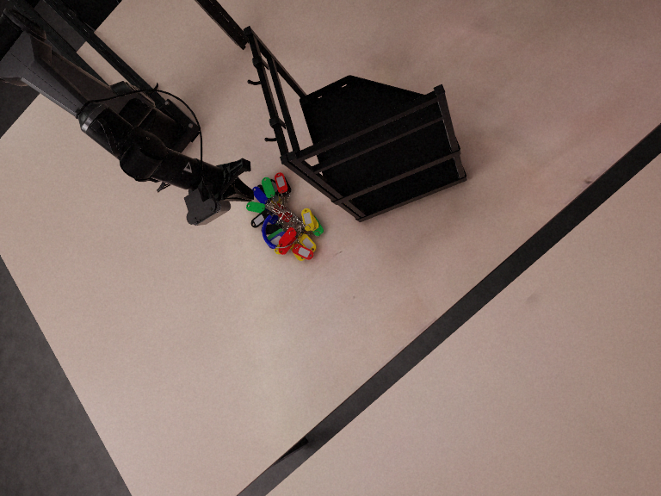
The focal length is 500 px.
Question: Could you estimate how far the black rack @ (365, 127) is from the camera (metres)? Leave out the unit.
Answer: 0.62

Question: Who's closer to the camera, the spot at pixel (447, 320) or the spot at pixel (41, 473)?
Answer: spot at pixel (447, 320)

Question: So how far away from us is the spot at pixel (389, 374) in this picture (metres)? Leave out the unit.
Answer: 1.68

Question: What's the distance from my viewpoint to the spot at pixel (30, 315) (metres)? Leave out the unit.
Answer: 2.23

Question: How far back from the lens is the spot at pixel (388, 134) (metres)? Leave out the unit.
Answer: 0.67

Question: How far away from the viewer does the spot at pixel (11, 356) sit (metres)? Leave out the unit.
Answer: 2.24

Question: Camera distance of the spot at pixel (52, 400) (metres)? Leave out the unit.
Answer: 2.12

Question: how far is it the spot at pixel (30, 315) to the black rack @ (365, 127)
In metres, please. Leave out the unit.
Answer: 2.18

